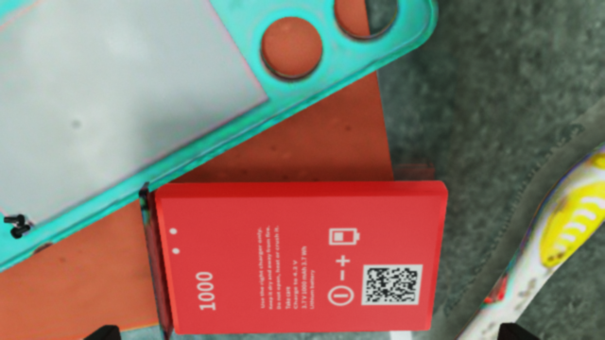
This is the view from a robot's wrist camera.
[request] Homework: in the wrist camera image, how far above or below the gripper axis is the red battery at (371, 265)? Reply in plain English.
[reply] Looking through the wrist camera, the vertical separation between the gripper's forward line and the red battery at (371, 265) is 0.7 centimetres up.
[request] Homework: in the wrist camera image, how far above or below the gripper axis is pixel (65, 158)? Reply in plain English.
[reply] Looking through the wrist camera, the vertical separation between the gripper's forward line and pixel (65, 158) is 3.4 centimetres up.
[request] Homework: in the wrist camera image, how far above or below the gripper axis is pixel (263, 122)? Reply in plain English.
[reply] Looking through the wrist camera, the vertical separation between the gripper's forward line and pixel (263, 122) is 4.3 centimetres up.
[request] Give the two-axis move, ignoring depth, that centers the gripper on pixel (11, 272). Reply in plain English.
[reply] In the wrist camera view, aligning the jaws with pixel (11, 272) takes a move of 7.6 centimetres to the left and 0.0 centimetres up.
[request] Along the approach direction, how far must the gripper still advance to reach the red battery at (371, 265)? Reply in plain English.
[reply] The approach depth from the fingertips to the red battery at (371, 265) is about 1.9 centimetres.
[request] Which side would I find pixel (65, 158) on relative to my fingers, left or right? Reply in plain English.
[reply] In the photo, pixel (65, 158) is found to the left of the gripper.
